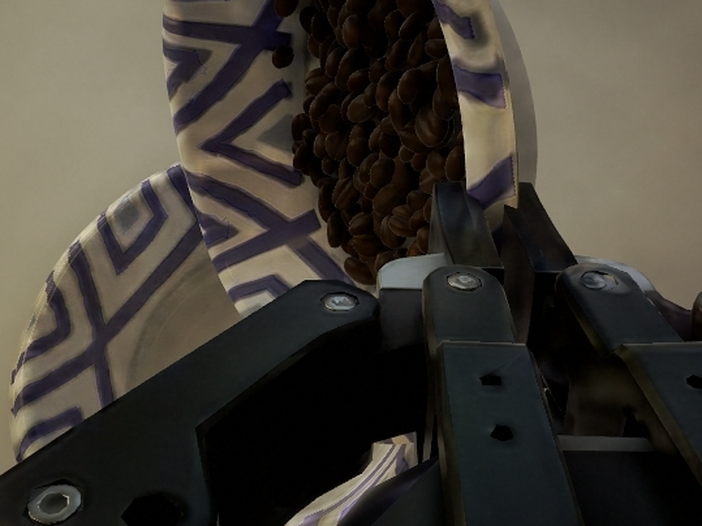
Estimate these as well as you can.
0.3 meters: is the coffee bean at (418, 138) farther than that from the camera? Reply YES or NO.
NO
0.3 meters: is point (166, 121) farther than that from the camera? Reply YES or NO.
YES
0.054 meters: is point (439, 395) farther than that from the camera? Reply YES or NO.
YES
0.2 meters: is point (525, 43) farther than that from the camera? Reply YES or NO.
YES
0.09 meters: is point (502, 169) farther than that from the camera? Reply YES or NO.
YES
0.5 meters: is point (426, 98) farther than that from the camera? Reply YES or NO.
NO
